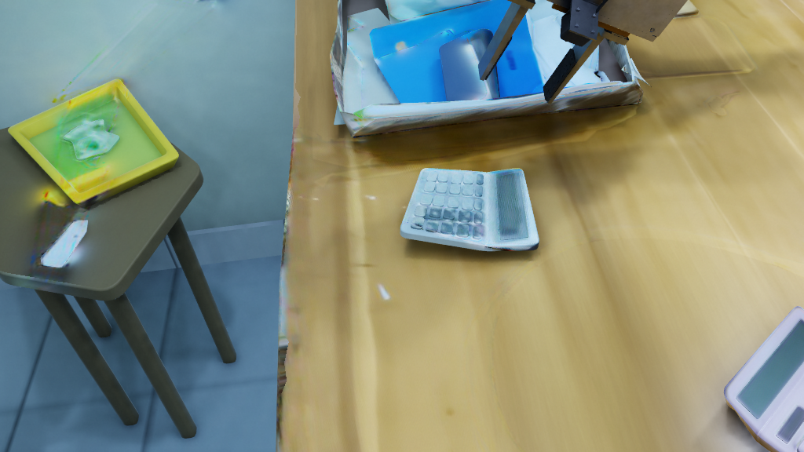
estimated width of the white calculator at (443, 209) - 12.3 cm.
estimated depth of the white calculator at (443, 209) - 71.6 cm.
